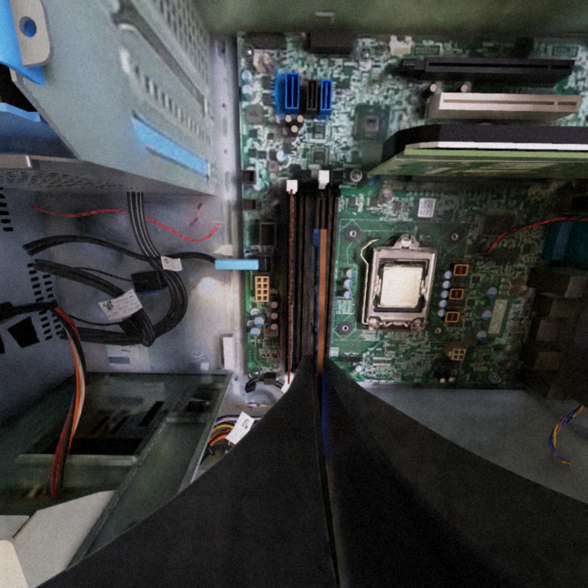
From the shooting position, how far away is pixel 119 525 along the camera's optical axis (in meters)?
0.124

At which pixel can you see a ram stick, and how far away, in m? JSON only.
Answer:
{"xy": [317, 253], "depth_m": 0.079}

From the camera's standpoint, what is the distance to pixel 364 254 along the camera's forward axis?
0.678ft

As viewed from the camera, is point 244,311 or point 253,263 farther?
point 244,311

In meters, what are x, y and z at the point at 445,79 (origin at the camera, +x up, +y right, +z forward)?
(0.136, 0.096, 0.174)

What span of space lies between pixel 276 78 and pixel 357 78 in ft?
0.171

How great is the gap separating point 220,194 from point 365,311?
143 mm

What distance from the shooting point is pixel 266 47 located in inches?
6.77

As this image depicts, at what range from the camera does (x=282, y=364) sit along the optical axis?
232mm

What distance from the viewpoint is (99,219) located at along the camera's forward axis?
20.8 cm

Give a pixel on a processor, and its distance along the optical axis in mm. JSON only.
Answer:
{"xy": [409, 273], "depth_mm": 203}

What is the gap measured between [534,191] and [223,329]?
0.255 meters

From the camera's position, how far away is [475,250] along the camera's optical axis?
0.206 m

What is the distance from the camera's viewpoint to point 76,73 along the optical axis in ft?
0.233

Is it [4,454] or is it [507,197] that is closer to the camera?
[4,454]

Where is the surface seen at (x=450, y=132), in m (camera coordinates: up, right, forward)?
(0.072, 0.070, 0.123)

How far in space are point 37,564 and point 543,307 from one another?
0.311m

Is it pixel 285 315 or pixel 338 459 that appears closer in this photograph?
pixel 338 459

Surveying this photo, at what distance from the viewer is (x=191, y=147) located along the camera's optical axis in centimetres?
15.0

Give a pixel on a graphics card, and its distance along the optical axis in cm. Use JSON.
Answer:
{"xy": [508, 143], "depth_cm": 12.3}
